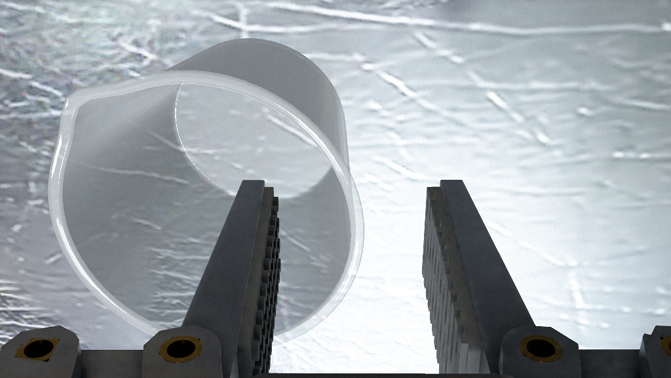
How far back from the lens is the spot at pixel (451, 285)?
0.138 metres

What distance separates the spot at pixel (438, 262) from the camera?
0.151 metres

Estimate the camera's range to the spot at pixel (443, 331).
0.142 metres

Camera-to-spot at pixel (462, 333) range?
0.127 metres

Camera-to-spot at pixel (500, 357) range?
0.113 metres

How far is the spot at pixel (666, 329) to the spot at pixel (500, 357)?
0.025 metres

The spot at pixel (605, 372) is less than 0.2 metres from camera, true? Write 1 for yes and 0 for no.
1

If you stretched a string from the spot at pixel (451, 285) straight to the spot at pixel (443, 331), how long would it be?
0.010 metres

